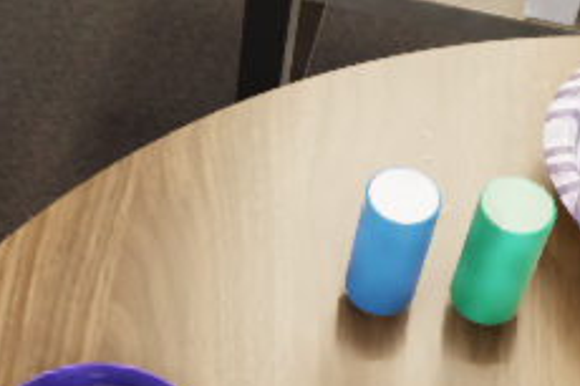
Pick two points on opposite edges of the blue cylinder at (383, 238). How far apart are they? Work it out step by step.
Actual span: about 2.9 cm
Opposite edges: (355, 232), (428, 250)
Span in the image = sqrt((428 - 355)^2 + (250 - 232)^2) = 75 px
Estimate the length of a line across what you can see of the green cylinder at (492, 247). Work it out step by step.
Actual span: about 2.8 cm
Opposite edges: (467, 239), (537, 262)
Span in the image = sqrt((537 - 467)^2 + (262 - 239)^2) = 74 px
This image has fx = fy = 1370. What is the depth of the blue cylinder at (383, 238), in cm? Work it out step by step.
Depth = focal length * actual span / span in the image = 1370 * 2.9 / 75 = 53.0 cm
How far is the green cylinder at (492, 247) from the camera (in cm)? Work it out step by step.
Depth = focal length * actual span / span in the image = 1370 * 2.8 / 74 = 51.8 cm
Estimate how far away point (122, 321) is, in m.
0.549
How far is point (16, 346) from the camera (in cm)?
54.0
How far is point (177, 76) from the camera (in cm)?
212.4
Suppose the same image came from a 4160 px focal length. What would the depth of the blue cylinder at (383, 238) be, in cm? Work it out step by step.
Depth = focal length * actual span / span in the image = 4160 * 2.9 / 75 = 160.9 cm
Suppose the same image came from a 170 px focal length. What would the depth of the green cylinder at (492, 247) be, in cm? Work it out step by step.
Depth = focal length * actual span / span in the image = 170 * 2.8 / 74 = 6.4 cm
